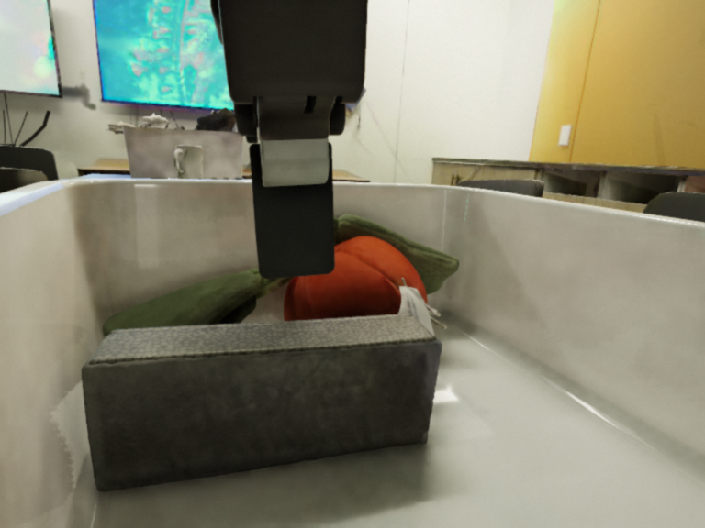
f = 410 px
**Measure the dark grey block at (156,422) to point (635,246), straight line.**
21.8 centimeters

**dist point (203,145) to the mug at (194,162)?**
10.3 centimeters

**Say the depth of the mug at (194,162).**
126.0 centimeters

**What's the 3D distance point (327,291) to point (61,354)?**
10.7 centimeters

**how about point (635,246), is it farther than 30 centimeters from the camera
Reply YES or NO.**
NO

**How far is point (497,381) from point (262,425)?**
13.8 centimeters

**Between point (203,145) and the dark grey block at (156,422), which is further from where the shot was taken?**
Point (203,145)

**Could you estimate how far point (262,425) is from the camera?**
14.9 centimeters

